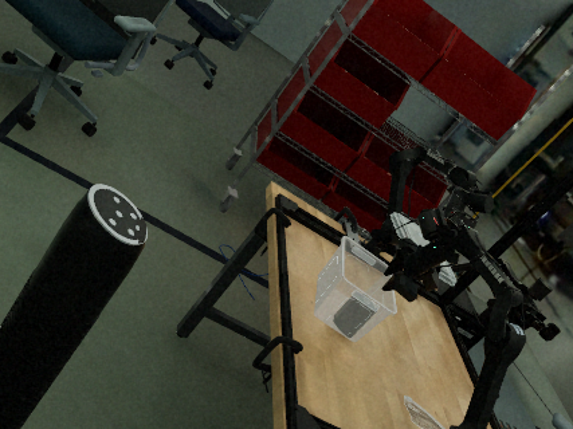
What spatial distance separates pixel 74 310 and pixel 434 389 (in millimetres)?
1070

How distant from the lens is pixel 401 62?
3.05m

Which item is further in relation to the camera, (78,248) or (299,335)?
(299,335)

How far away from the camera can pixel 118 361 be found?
204.8 centimetres

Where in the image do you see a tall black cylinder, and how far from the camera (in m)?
(3, 376), 1.099 m

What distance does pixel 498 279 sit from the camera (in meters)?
1.29

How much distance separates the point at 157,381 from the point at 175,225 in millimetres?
1019

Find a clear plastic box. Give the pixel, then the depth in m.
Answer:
(336,304), 1.534 m

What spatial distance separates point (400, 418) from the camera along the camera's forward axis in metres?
1.45

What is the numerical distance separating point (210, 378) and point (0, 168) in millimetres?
1247

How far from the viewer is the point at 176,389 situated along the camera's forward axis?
211.7cm

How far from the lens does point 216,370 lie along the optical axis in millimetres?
2326

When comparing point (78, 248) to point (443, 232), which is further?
point (443, 232)

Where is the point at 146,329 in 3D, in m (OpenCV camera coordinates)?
(-0.541, 0.445, 2.258)

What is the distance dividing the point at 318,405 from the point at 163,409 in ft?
2.98

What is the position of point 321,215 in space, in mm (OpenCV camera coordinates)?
(127, 3, 2152)

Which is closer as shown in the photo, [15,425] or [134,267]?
[15,425]

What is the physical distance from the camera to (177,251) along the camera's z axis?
279.1 centimetres

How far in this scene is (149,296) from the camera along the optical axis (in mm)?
2412
